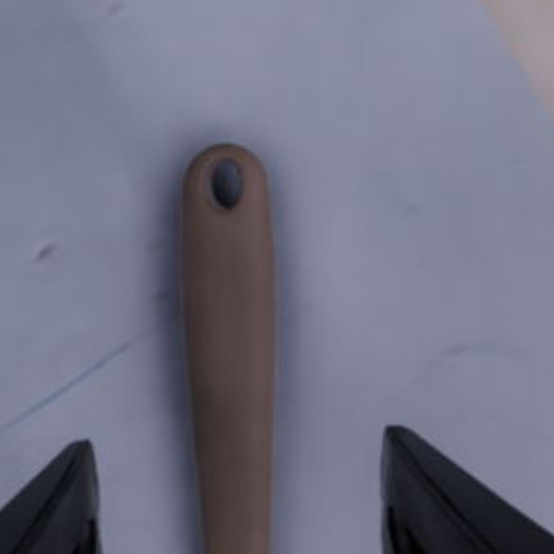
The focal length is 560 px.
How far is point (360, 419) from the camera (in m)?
0.153
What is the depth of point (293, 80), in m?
0.150
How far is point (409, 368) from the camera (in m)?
0.153
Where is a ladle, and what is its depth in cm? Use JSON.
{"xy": [219, 374], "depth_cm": 13.4}
